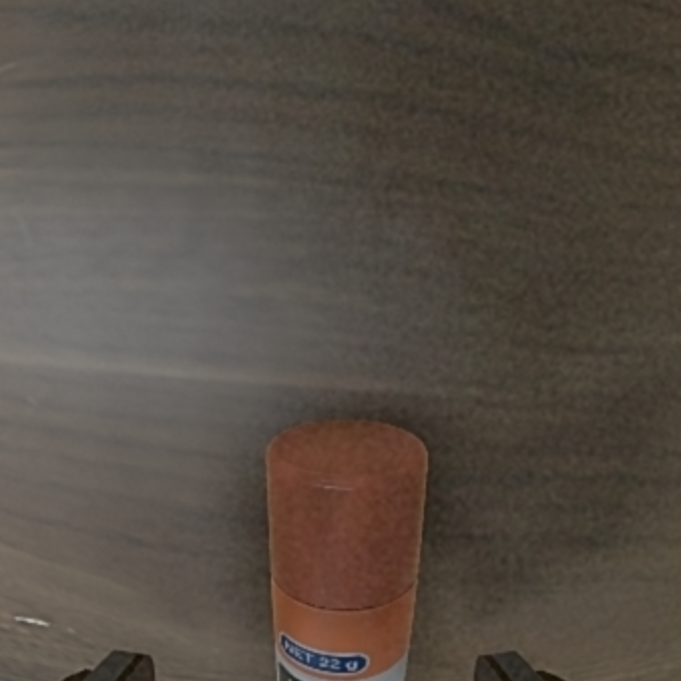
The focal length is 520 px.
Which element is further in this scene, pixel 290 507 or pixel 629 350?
pixel 629 350

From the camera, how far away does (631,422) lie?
0.10m

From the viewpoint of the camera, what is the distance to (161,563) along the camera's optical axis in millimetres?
104

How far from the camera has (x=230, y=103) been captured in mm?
87

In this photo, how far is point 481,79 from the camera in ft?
0.29

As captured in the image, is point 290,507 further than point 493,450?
No

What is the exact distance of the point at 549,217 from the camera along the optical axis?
0.09 m

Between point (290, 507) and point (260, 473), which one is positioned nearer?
point (290, 507)

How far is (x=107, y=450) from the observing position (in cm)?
9.9

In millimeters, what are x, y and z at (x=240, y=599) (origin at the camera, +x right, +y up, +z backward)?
(-23, -59, -107)

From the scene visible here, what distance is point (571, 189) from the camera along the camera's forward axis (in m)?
0.09

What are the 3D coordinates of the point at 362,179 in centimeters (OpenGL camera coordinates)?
(0.4, 2.9, -9.1)

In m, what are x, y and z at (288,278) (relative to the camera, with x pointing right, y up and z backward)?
(-0.010, 0.011, -0.094)

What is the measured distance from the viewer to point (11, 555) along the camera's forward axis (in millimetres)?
103

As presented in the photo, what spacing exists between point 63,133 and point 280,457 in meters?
0.07

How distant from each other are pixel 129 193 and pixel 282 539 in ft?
0.22

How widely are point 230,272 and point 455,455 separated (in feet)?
0.19

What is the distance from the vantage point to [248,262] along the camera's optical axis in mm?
93

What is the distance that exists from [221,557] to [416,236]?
0.08 m

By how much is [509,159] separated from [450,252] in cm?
2.2
